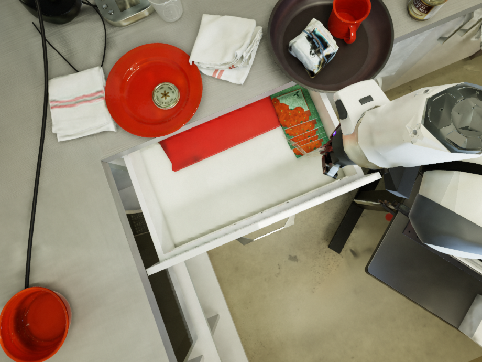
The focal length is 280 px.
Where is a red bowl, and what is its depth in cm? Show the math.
Pixel: (20, 321)
Edge pixels: (0, 314), (66, 336)
Size in the image = sqrt((66 - 0)**2 + (336 - 314)**2) = 70 px
Real size ~ 16.4 cm
Depth = focal length * real size / size in the image = 280 * 16.4 / 70 = 65.6 cm
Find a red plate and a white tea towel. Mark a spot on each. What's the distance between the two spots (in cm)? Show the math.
Red plate: at (155, 61), depth ~ 76.9 cm
White tea towel: at (83, 114), depth ~ 74.1 cm
Difference across the image ~ 23.1 cm
Depth difference = 76.9 - 74.1 = 2.8 cm
Total distance = sqrt(difference across the image**2 + depth difference**2) = sqrt(23.1**2 + 2.8**2) = 23.3 cm
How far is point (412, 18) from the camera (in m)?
0.76
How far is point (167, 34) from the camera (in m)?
0.78
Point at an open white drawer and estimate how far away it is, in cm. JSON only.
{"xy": [266, 183], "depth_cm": 89.9}
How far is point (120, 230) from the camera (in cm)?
71.6
